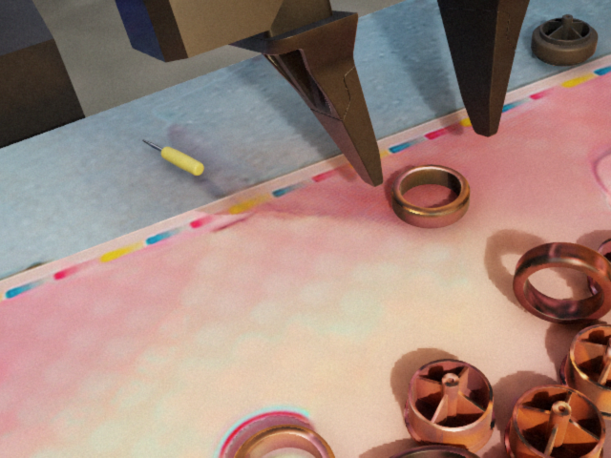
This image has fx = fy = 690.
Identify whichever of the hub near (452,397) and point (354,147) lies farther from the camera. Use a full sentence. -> Measured from the camera, the farther of the hub near (452,397) and point (354,147) is point (354,147).
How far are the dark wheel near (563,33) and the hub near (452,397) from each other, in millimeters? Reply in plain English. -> Straight-line distance, the dark wheel near (563,33) to the hub near (452,397): 233 mm.
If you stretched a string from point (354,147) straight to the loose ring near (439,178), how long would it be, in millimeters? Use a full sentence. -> The vector from point (354,147) to the loose ring near (439,178) has a length of 64 mm.
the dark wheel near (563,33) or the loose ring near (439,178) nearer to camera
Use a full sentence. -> Of the dark wheel near (563,33) and the loose ring near (439,178), the camera is closer to the loose ring.
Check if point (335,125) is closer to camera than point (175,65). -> Yes
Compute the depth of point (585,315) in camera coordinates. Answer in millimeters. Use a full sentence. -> The estimated depth of point (585,315) from the camera is 234 mm.
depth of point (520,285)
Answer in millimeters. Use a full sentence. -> The depth of point (520,285) is 234 mm.
